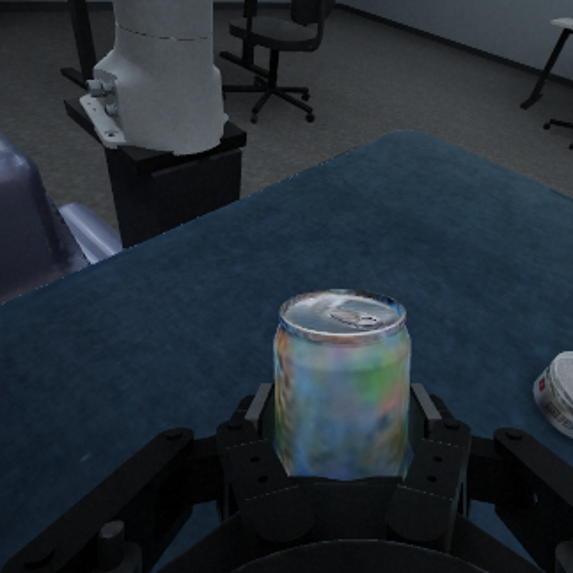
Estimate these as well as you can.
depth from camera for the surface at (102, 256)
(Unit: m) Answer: Close to 0.878 m.
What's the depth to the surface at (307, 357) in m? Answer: 0.142 m from the camera.
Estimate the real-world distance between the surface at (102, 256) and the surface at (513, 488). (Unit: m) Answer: That's roughly 0.888 m.
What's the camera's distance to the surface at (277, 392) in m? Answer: 0.162 m or so.
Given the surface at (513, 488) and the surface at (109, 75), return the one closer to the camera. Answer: The surface at (513, 488) is nearer the lens.
